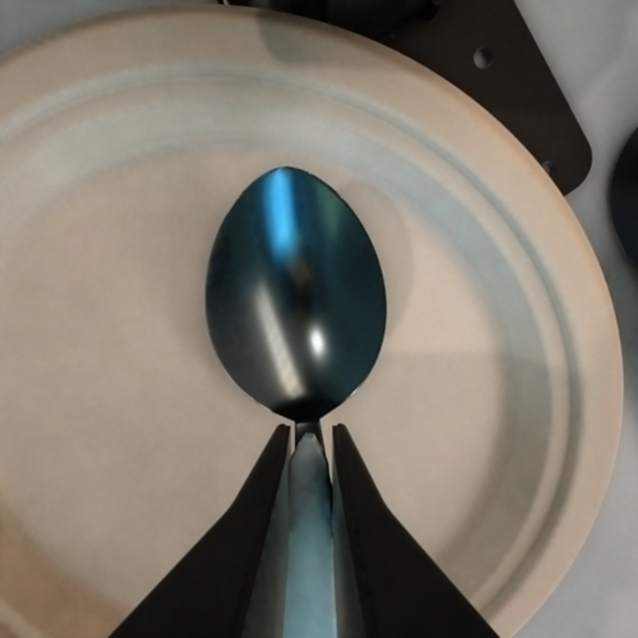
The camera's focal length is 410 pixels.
> How far is pixel (445, 550) away from pixel (266, 298)? Measure in centimetres.
11.6 cm
> Pixel (393, 26) is how far from the camera? Measure in centimetres.
11.7 cm
> How far is pixel (330, 49) from where the picture was taken? Measure in centimetres.
9.2 cm
> Quick one: pixel (356, 404) nearer the lens than pixel (266, 298)?
no
> Now find how far pixel (393, 26) is from pixel (330, 49). Measure in centimetres.
3.8 cm
> Under 10 cm from the camera, pixel (445, 550)?
no
> What distance is pixel (405, 371) from the camera at? Measure in centimetres.
12.8 cm
